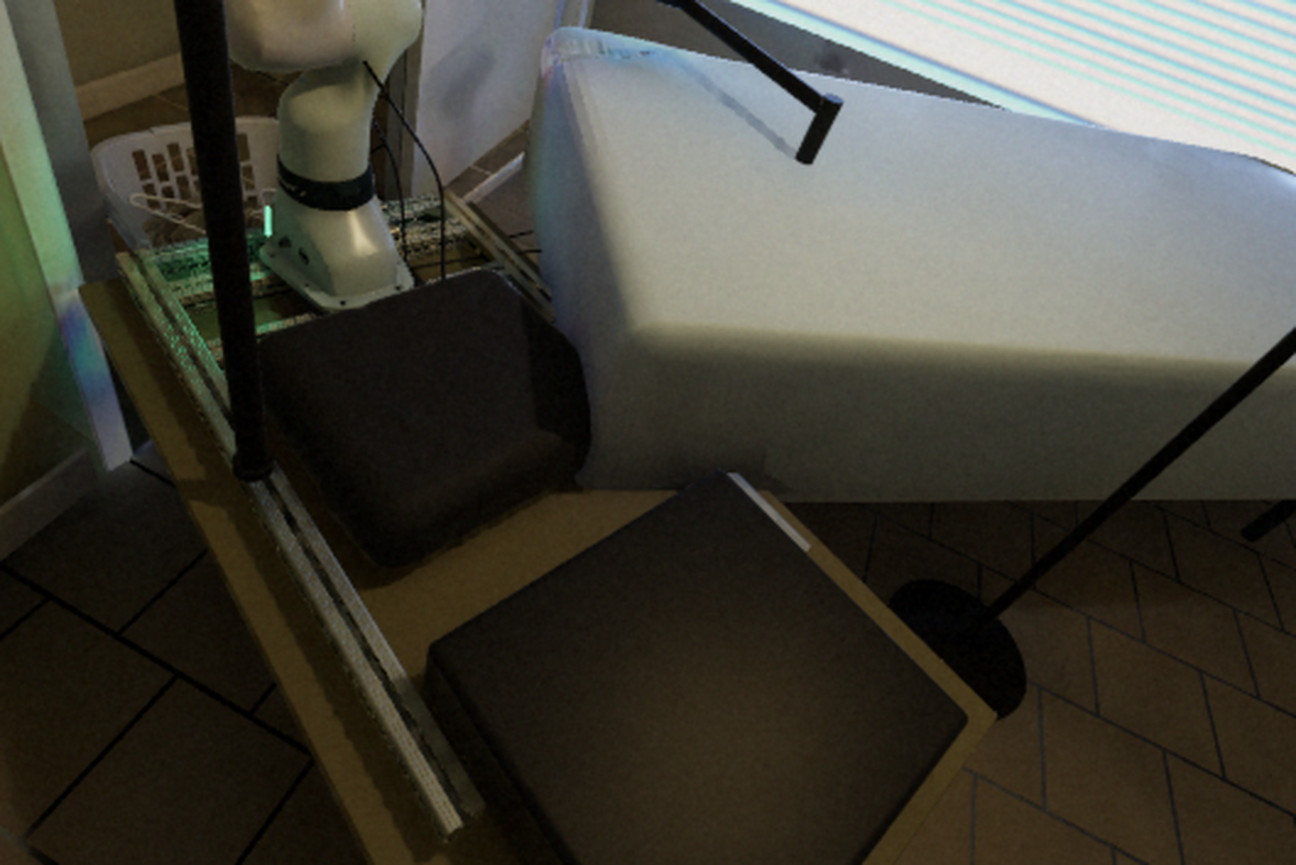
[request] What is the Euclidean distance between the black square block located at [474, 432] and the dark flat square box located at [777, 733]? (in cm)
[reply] 42 cm
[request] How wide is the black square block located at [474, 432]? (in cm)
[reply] 35 cm
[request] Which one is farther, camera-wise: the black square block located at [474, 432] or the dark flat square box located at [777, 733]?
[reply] The black square block
